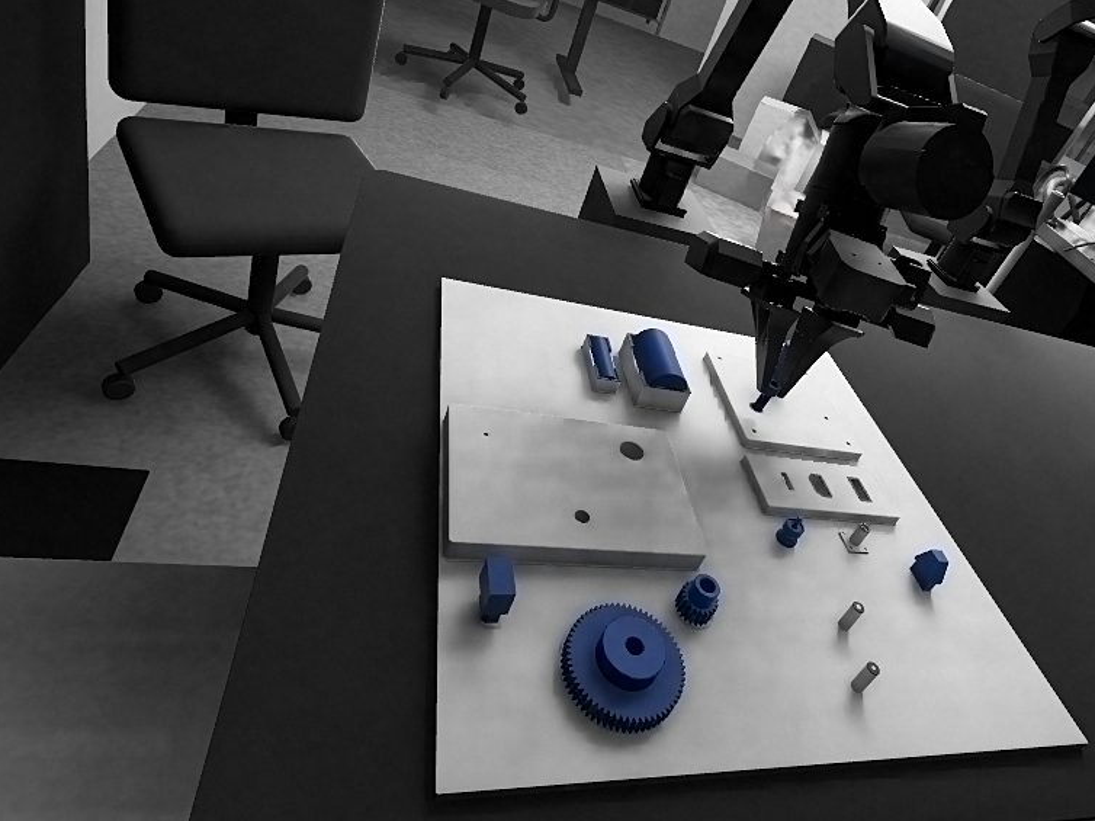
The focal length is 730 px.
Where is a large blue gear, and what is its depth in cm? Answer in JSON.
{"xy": [613, 669], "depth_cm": 33.8}
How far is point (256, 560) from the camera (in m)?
1.275
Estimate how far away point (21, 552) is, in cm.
113.6
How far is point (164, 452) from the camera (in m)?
1.380
